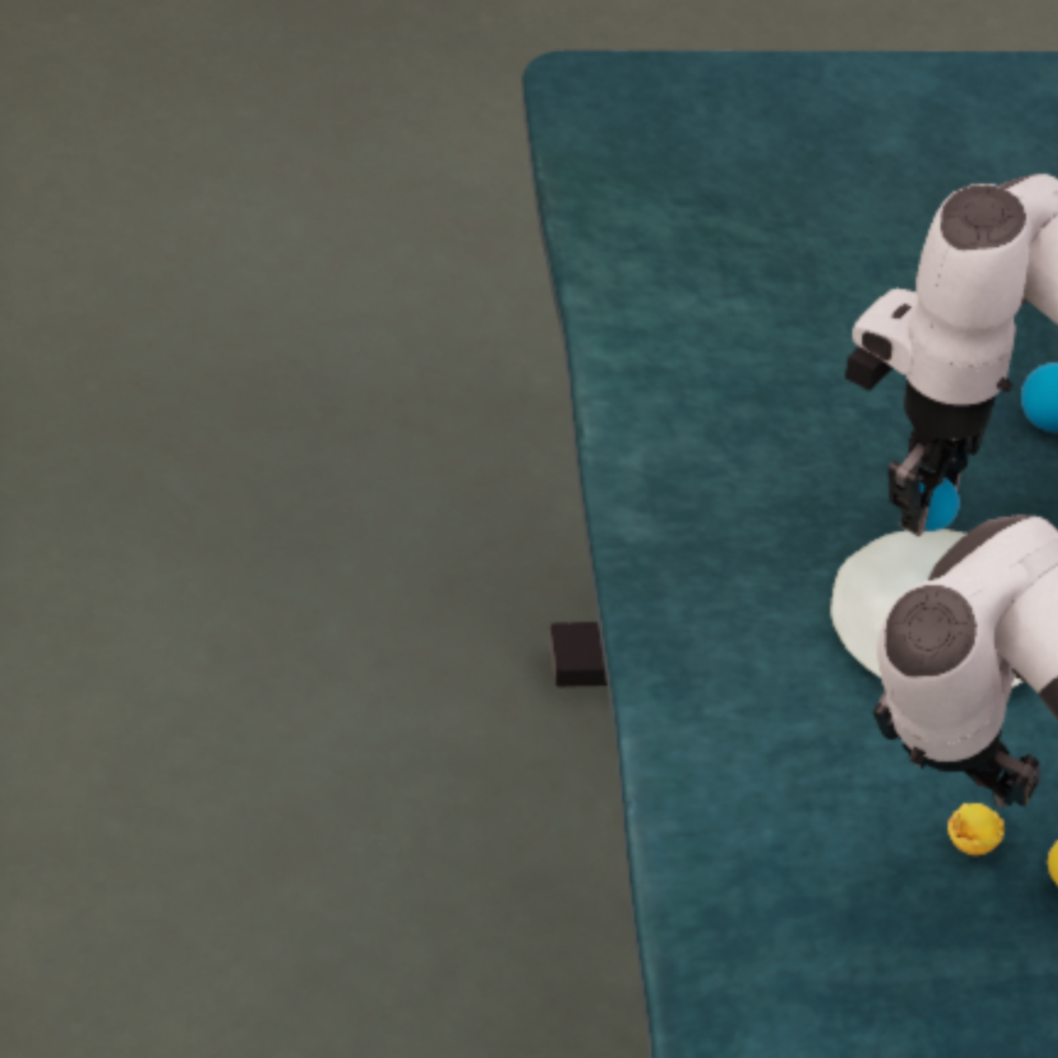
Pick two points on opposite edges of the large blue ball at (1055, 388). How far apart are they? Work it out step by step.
True span: about 6.4 cm
Endpoints: (1055, 362), (1055, 433)
Span in the image = 433 - 362 = 71 px
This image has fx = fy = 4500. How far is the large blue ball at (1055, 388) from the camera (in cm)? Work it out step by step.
Depth = focal length * true span / span in the image = 4500 * 6.4 / 71 = 405.6 cm
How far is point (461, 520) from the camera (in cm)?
490.0
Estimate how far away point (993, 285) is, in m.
3.639
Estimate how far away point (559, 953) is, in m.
4.494
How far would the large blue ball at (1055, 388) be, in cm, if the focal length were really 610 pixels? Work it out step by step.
Depth = focal length * true span / span in the image = 610 * 6.4 / 71 = 55.0 cm
